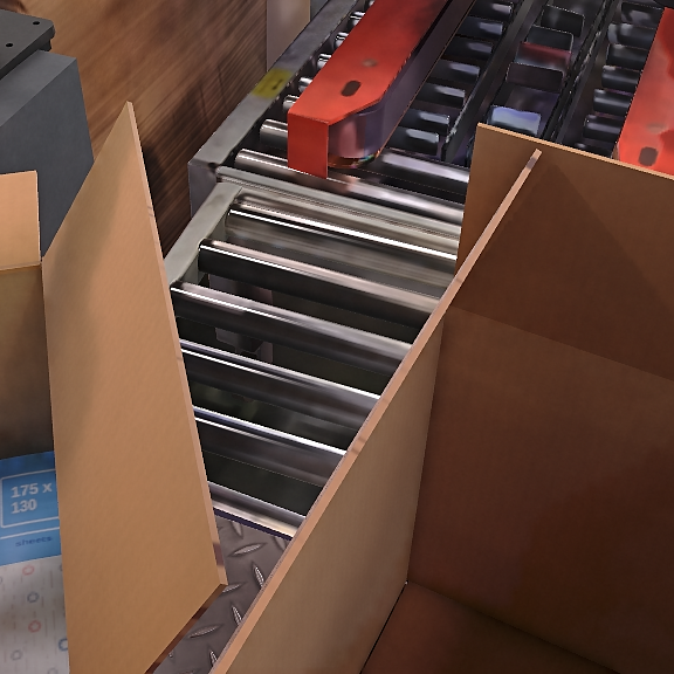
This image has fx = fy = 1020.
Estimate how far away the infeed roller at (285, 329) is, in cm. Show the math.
Physical span ~ 3.8 cm
Opposite edges: (281, 346), (291, 311)
Apparent span = sqrt((291 - 281)**2 + (346 - 311)**2) = 36 px
Distance = focal length * physical span / apparent span = 1020 * 3.8 / 36 = 107.7 cm
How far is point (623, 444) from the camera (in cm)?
63.2
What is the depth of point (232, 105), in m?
1.638
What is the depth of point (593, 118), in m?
1.328
